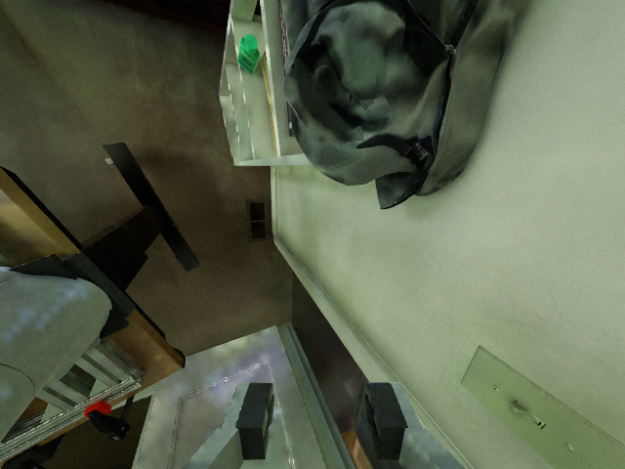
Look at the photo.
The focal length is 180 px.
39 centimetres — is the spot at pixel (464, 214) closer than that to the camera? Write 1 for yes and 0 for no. 1
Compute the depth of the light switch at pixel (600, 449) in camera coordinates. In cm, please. 17.4 centimetres from the camera.
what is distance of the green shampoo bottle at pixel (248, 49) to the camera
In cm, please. Roughly 37.2 centimetres from the viewpoint.
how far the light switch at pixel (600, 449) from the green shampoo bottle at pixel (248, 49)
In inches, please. Around 28.9 inches.
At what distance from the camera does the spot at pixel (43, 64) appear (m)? I'd estimate 0.669 metres.
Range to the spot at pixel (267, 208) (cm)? Close to 119.2 centimetres.
